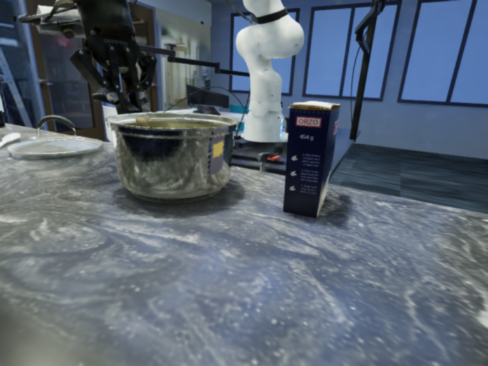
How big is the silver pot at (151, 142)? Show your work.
Actual size ≈ 15.0 cm
Opposite edges: (113, 145), (231, 166)
Size in the image = sqrt((231 - 113)^2 + (166 - 145)^2) = 120 px
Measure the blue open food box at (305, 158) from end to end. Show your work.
Actual size ≈ 13.4 cm
Opposite edges: (298, 214), (314, 101)
Size in the image = sqrt((314 - 298)^2 + (214 - 101)^2) = 114 px
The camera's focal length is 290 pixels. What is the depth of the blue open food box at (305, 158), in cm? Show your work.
Depth = focal length * actual size / size in the image = 290 * 13.4 / 114 = 34.1 cm
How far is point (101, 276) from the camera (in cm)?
22.5
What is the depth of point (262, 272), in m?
0.238
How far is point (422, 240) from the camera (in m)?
0.302
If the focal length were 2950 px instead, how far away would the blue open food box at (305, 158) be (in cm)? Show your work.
Depth = focal length * actual size / size in the image = 2950 * 13.4 / 114 = 346.8 cm
